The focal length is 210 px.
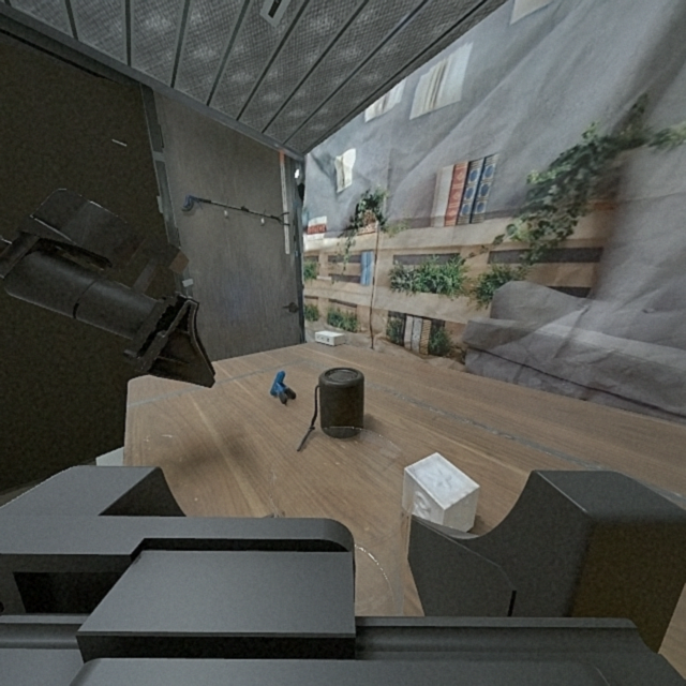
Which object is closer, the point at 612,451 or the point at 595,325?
the point at 612,451

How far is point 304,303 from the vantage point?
1163 millimetres

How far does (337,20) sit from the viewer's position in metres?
1.051

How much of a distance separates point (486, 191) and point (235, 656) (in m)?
0.743

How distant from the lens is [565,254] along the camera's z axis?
0.459 meters

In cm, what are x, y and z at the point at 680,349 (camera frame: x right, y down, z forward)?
(60.1, 1.2, 37.8)

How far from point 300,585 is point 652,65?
775mm

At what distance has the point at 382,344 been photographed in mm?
853

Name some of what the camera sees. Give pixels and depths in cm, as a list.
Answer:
- black speaker (351,393): 34.0 cm

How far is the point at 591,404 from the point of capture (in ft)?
1.508

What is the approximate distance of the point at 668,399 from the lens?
1.312ft

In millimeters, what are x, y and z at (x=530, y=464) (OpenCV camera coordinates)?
(268, 174, 303)

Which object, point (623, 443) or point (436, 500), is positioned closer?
point (436, 500)

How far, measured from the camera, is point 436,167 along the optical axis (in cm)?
58.8

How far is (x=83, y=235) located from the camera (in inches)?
8.76

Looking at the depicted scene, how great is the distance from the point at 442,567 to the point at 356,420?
284 millimetres

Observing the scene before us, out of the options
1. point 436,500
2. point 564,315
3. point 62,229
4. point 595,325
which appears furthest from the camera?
point 564,315

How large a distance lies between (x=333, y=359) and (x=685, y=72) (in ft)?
2.931
